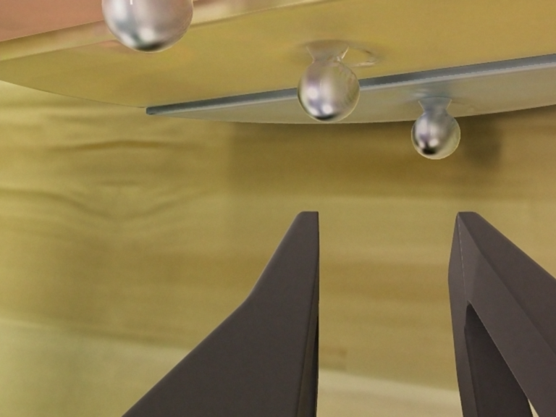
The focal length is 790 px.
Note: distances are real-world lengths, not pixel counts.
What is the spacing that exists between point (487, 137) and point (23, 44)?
188mm

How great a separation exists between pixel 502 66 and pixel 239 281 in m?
0.193

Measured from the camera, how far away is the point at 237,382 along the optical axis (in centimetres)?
7.2

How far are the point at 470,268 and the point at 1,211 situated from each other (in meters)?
0.420

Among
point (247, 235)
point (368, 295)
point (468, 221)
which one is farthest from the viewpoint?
point (247, 235)

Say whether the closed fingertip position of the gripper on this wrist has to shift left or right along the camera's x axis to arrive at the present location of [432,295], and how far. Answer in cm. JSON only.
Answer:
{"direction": "right", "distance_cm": 4.9}

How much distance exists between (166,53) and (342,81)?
5.3 centimetres

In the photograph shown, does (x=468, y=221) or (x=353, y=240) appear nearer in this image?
(x=468, y=221)

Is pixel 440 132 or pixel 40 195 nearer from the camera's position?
pixel 440 132

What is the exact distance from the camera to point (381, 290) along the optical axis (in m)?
0.350

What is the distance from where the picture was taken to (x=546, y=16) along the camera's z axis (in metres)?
0.192

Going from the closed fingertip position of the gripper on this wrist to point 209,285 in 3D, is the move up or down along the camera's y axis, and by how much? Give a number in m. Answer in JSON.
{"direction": "down", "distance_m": 0.034}

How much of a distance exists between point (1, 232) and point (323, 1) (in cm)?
35.3

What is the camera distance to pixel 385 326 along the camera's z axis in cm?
34.9

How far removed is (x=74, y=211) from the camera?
45.1 centimetres

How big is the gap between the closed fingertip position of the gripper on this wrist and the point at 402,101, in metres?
0.168

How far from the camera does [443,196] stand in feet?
1.105

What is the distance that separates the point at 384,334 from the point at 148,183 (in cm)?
15.4

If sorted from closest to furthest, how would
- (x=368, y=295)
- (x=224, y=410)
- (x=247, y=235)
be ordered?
(x=224, y=410) < (x=368, y=295) < (x=247, y=235)

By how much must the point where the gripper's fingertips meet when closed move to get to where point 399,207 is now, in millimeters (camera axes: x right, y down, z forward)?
(36, -6, 222)

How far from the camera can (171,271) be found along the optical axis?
41.3 cm

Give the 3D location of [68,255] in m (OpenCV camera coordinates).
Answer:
(-0.118, 0.026, 0.452)

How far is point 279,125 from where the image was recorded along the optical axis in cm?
38.2

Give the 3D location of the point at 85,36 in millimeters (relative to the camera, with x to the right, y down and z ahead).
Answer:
(-53, -47, 220)

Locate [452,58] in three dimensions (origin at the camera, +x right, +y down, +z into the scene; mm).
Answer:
(52, -45, 233)

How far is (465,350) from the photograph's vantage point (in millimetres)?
114
